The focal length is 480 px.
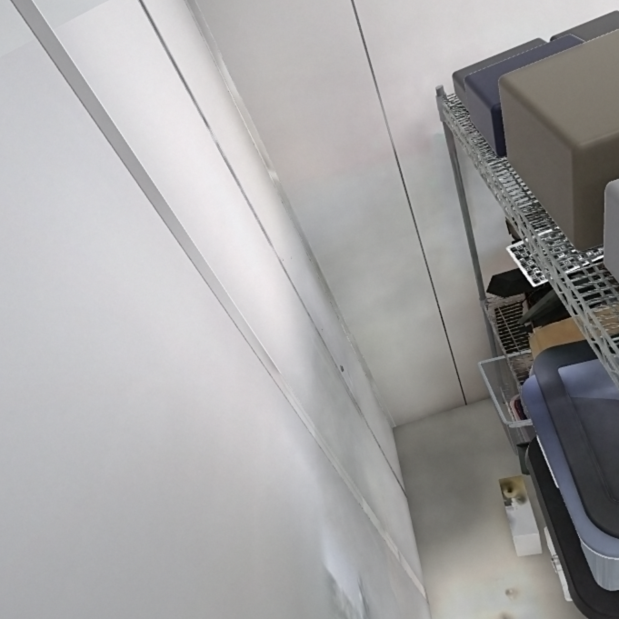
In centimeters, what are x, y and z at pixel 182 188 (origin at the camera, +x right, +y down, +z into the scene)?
(-22.3, -21.2, 89.9)

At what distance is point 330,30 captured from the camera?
145.3 centimetres

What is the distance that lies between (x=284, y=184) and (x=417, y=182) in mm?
473

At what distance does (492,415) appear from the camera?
2.386 m

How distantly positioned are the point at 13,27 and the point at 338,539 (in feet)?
3.366

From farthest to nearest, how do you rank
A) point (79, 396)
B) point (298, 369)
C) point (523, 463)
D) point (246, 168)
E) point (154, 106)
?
point (523, 463), point (246, 168), point (298, 369), point (154, 106), point (79, 396)

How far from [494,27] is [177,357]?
1397mm

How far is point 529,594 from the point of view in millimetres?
1732

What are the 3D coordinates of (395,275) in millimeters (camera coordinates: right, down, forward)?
(365, -133, 1975)

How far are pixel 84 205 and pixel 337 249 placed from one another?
1.356 meters

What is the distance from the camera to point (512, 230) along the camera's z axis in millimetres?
1754

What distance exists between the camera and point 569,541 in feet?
3.050

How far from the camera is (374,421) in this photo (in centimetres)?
209.8

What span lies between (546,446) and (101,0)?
1074 millimetres

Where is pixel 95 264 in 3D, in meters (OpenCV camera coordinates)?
(-0.239, -0.048, 0.570)

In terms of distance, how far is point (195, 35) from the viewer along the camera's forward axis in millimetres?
1379

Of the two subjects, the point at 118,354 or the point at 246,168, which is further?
the point at 246,168

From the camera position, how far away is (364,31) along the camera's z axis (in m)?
1.455

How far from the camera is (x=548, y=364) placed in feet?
3.117

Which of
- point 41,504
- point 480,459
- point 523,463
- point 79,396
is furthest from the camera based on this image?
point 480,459

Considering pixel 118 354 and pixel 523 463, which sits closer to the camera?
pixel 118 354

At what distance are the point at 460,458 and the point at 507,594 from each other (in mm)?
650
